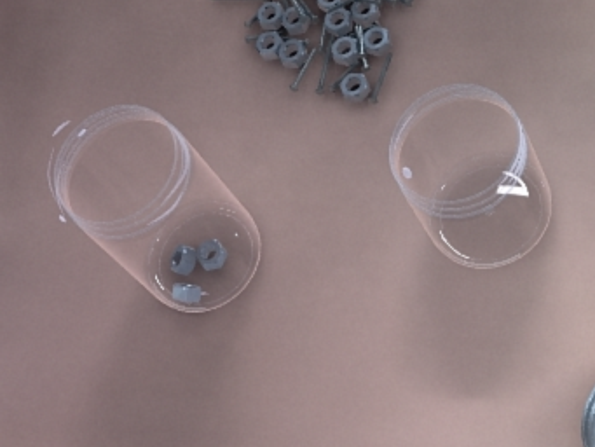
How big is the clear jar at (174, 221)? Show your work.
Actual size ≈ 15.2 cm
Edge pixels: (73, 129), (247, 286)
Size in the image = √((247 - 73)² + (286 - 129)²) = 234 px
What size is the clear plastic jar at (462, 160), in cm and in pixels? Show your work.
Actual size ≈ 11.7 cm
Edge pixels: (429, 92), (513, 261)
Size in the image = √((513 - 429)² + (261 - 92)²) = 189 px
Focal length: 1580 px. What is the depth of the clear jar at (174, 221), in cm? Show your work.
Depth = focal length × actual size / size in the image = 1580 × 15.2 / 234 = 102.6 cm
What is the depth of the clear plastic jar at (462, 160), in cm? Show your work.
Depth = focal length × actual size / size in the image = 1580 × 11.7 / 189 = 97.8 cm
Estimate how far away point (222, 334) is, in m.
1.023
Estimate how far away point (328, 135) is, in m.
1.060
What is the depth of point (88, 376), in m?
1.036
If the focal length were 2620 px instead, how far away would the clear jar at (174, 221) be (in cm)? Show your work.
Depth = focal length × actual size / size in the image = 2620 × 15.2 / 234 = 170.2 cm
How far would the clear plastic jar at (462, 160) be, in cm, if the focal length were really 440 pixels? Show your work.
Depth = focal length × actual size / size in the image = 440 × 11.7 / 189 = 27.2 cm
